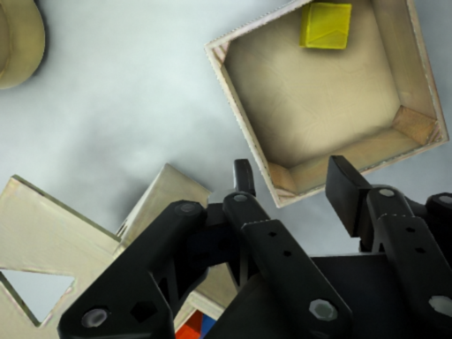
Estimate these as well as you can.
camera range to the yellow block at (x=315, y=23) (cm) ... 25.0
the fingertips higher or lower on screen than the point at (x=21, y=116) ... lower
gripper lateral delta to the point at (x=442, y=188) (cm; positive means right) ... 17.6
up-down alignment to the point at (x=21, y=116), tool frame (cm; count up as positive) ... -1.3
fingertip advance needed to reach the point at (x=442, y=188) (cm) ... 13.2
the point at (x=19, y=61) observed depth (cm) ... 25.9
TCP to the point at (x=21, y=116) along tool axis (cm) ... 15.6
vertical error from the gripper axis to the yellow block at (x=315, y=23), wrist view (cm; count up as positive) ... 6.5
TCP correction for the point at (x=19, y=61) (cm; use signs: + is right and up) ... [-17.8, 3.9]
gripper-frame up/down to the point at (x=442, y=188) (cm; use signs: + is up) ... -7.8
